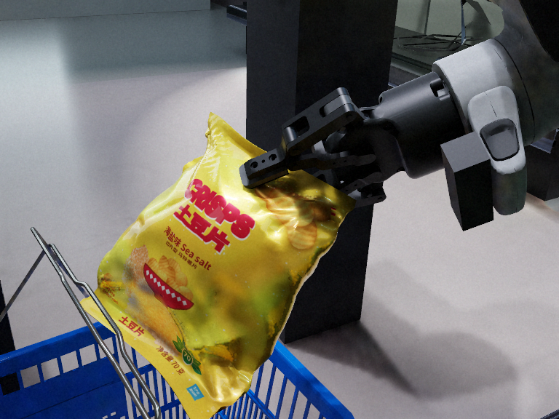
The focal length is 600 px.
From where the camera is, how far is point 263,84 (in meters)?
0.796

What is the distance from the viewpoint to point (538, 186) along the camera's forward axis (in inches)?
54.59

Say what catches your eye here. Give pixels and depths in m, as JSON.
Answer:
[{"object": "blue shopping basket", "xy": [93, 388], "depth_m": 0.645}]

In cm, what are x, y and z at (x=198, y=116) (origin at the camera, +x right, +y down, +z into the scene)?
(-25.0, -28.8, 183.6)

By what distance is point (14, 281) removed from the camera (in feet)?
3.373

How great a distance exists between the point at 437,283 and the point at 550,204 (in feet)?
1.548

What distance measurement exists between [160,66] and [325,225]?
2.039 metres

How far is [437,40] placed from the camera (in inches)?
73.62

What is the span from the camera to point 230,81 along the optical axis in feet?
7.209

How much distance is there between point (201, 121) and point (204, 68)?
0.640m

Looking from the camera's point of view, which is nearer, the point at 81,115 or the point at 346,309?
the point at 346,309

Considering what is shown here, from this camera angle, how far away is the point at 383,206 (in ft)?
4.352

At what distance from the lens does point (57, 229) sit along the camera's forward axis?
119.2 cm

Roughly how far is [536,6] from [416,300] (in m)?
0.693

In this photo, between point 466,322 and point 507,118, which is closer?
point 507,118

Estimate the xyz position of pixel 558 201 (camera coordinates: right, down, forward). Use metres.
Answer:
(0.646, -0.018, 1.378)

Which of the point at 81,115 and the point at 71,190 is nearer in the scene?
the point at 71,190

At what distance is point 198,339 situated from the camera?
0.467 metres
